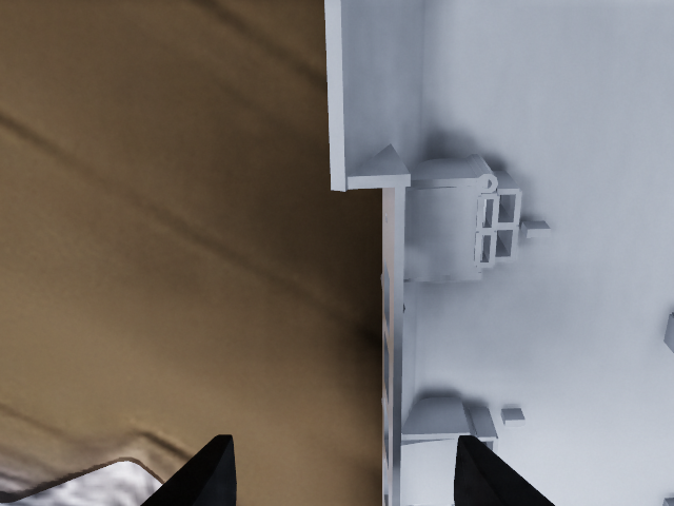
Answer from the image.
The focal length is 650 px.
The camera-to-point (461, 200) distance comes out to 12.9 cm.
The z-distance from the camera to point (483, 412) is 16.4 cm.
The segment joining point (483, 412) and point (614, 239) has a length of 5.3 cm.
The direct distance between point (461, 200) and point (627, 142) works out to 4.0 cm.
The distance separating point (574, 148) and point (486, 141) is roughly 1.9 cm.
